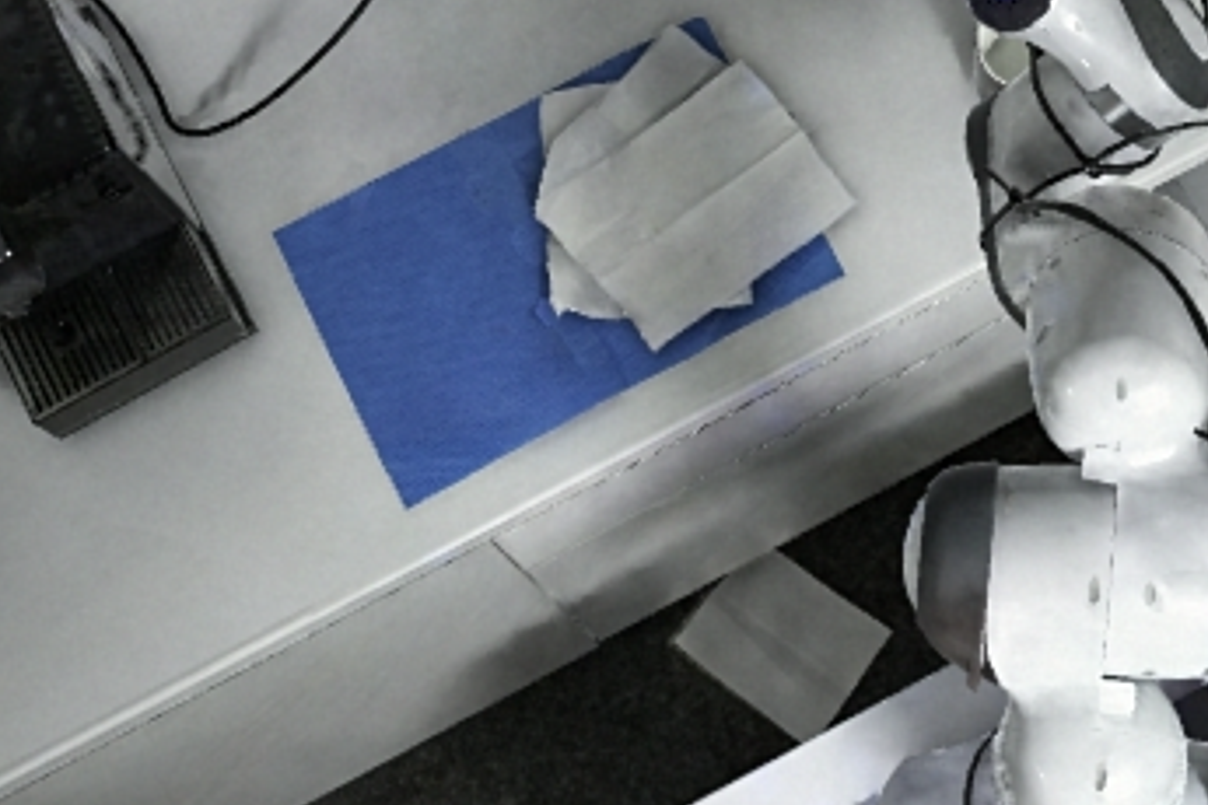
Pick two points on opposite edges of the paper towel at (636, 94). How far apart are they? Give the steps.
Real span ≈ 16.1 cm
Edge pixels: (543, 170), (698, 45)
Apparent span = sqrt((698 - 543)^2 + (170 - 45)^2) = 199 px
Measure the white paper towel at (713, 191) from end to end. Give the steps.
Real span ≈ 20.1 cm
Edge pixels: (593, 279), (800, 129)
Apparent span = sqrt((800 - 593)^2 + (279 - 129)^2) = 256 px
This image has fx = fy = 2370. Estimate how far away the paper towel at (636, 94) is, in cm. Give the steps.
Depth = focal length * real span / apparent span = 2370 * 16.1 / 199 = 191.7 cm
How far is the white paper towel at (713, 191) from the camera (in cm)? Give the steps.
Depth = focal length * real span / apparent span = 2370 * 20.1 / 256 = 186.1 cm
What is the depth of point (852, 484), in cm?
246.9
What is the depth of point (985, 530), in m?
1.24
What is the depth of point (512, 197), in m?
1.89
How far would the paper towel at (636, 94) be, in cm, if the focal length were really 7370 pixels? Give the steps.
Depth = focal length * real span / apparent span = 7370 * 16.1 / 199 = 596.3 cm
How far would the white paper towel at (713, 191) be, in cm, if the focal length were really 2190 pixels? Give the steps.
Depth = focal length * real span / apparent span = 2190 * 20.1 / 256 = 171.9 cm
